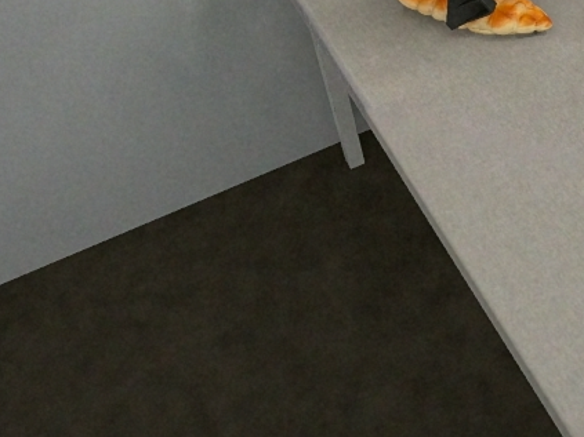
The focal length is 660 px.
Check whether the distance from the camera to the point at (x=344, y=262) exceeds 10 feet. No.
Between the point at (x=271, y=385) and the point at (x=344, y=262), what's the distance? 1.0 feet.
Can you see whether the point at (x=359, y=87) or the point at (x=268, y=386) is farther from the camera? The point at (x=268, y=386).
what is distance of the point at (x=126, y=382) to the camera 5.1 feet.
How far does the camera sit from the point at (x=118, y=109)? 4.8 feet.
What's the depth of the point at (x=112, y=164) in this frame? 5.2 feet.
The point at (x=126, y=382) to the point at (x=268, y=386), how far? 1.0 feet.
Give the depth of the point at (x=271, y=385) relative to the camera. 4.8 feet.
